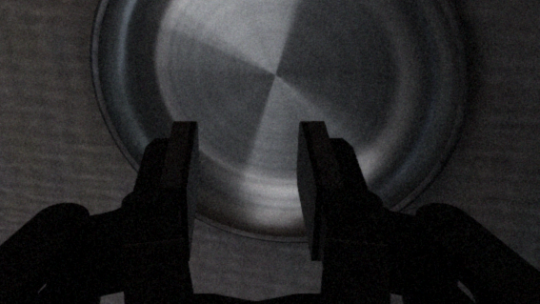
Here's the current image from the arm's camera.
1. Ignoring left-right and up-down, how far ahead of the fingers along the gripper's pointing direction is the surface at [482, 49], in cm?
5.5 centimetres.
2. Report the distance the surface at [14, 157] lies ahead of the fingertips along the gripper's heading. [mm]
100 millimetres.
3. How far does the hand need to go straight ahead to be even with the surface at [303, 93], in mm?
68 millimetres.
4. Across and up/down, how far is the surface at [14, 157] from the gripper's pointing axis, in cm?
10.6 centimetres left, then 5.9 centimetres down.
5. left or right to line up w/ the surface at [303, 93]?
Right.
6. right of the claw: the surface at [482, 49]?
Yes.
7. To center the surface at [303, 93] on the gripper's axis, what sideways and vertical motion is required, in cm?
2.2 centimetres right, then 1.1 centimetres down.
